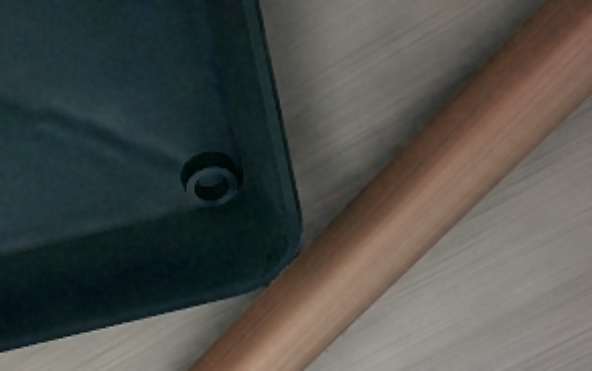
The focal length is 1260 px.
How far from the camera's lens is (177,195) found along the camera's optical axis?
1.044 ft

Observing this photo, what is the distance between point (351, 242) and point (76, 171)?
0.072 m

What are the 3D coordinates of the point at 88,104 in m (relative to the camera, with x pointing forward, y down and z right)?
(0.295, -0.019, -0.049)

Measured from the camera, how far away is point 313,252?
0.330 meters

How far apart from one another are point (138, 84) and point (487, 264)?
4.84 inches

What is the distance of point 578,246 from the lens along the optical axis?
36.4cm

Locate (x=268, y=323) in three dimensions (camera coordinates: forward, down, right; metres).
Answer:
(0.335, 0.037, -0.007)

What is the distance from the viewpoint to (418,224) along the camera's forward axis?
1.031ft

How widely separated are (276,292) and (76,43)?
92 mm

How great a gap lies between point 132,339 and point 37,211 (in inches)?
2.34

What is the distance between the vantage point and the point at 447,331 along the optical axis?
14.87 inches

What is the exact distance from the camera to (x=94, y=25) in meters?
0.282

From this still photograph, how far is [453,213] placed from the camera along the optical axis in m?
0.314

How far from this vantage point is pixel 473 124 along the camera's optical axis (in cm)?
30.3

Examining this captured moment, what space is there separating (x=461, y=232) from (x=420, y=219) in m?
0.041

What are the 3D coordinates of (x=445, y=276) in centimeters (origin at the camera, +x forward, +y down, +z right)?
(36.2, 2.6, 4.2)

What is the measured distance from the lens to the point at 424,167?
0.310 m

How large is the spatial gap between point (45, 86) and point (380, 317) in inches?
5.10
